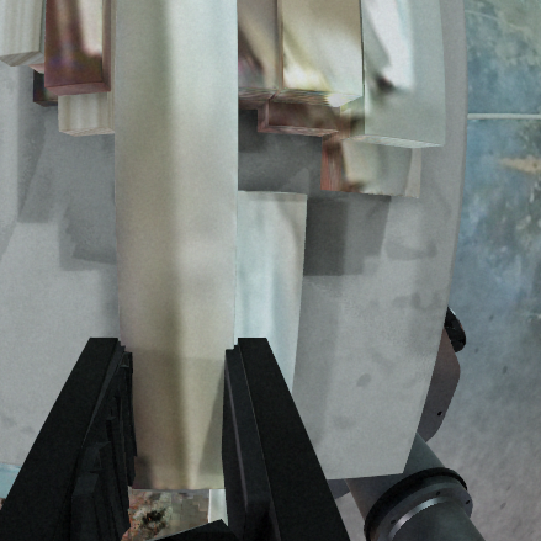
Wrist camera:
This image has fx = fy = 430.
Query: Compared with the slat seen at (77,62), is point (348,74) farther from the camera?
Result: Yes.
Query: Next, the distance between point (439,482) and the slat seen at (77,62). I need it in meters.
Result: 0.525
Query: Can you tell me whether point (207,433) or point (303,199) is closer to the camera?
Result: point (207,433)
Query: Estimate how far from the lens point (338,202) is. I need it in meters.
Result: 0.216
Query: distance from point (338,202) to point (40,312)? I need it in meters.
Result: 0.163
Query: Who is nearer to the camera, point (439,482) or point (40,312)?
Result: point (40,312)
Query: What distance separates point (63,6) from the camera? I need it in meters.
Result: 0.114
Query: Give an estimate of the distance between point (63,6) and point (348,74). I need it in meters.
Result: 0.102
